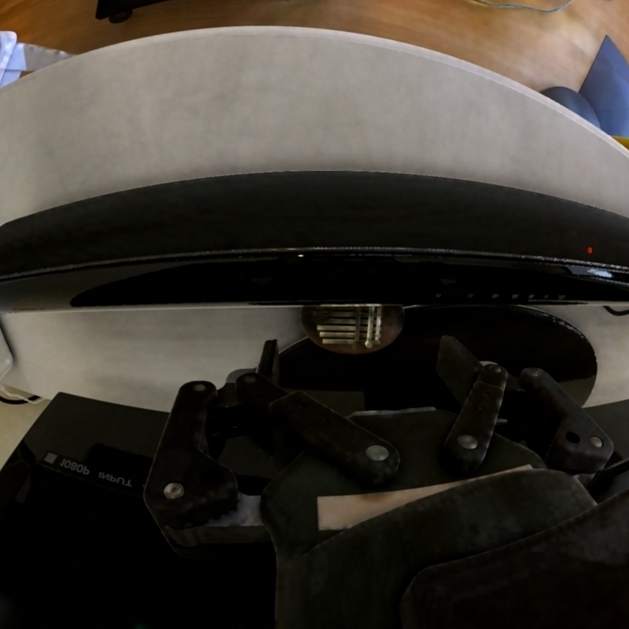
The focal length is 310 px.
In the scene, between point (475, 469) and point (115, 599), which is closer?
point (475, 469)

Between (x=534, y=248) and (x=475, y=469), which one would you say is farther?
(x=534, y=248)

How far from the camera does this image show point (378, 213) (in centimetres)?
13.0

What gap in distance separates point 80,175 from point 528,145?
1.088 ft

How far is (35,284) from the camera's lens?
0.435 ft

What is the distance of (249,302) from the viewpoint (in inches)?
5.87

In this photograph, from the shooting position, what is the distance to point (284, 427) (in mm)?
90

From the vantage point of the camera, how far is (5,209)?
0.178 metres

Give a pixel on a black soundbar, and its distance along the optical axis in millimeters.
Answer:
[110,243], 129 millimeters

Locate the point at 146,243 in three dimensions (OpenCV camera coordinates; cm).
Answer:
(-7.8, -3.3, 12.9)

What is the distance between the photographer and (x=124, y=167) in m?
0.176

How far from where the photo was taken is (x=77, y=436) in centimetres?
18.7

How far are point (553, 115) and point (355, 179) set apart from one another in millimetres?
180

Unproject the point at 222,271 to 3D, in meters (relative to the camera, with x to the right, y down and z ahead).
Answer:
(-0.040, -0.019, 0.133)

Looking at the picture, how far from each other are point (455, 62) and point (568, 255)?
0.471 ft

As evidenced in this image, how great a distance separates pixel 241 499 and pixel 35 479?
21.8 cm

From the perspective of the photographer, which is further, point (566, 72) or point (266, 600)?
point (566, 72)

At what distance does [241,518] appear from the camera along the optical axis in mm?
65
